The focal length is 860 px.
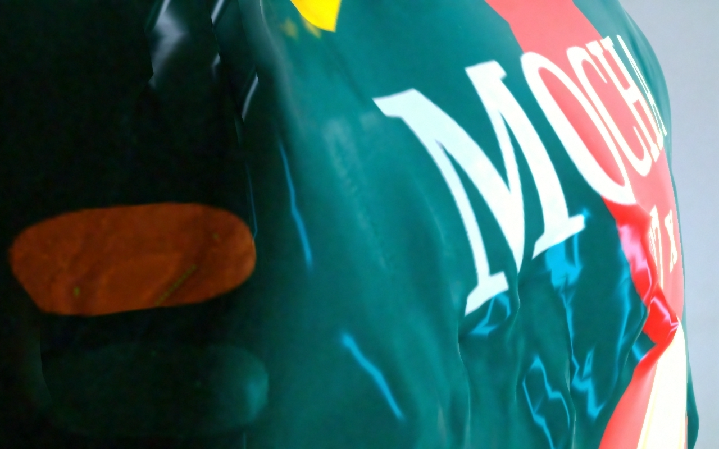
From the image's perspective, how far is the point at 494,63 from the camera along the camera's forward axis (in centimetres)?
10.2

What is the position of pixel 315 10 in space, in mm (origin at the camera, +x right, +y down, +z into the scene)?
(-4, -20, 82)

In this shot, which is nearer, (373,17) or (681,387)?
(373,17)

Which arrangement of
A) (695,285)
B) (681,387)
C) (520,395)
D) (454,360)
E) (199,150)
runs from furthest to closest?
(695,285) > (681,387) > (520,395) > (454,360) > (199,150)

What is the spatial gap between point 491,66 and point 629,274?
0.032 metres

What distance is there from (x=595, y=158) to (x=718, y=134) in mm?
324

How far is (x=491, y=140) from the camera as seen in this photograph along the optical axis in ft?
0.298

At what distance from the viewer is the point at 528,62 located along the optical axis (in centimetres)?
11.2

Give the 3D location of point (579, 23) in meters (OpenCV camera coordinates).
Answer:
(0.039, -0.035, 0.152)

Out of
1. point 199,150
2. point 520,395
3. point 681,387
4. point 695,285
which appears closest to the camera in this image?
point 199,150

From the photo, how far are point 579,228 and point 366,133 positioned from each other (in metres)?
0.043

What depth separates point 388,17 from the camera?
0.302 feet

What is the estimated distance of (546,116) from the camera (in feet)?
0.342

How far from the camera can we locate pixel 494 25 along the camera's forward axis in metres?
0.111

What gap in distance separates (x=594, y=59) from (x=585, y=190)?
0.162 ft

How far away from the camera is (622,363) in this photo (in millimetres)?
108

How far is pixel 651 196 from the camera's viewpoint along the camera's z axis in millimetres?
135

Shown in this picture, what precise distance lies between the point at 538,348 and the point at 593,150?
3.0 centimetres

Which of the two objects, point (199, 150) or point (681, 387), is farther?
point (681, 387)

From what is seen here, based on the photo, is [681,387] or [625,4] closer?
[681,387]

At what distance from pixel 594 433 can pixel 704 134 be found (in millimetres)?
335

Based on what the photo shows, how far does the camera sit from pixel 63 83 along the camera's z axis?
0.049m

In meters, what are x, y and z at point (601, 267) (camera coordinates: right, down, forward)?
(0.030, 0.005, 0.105)
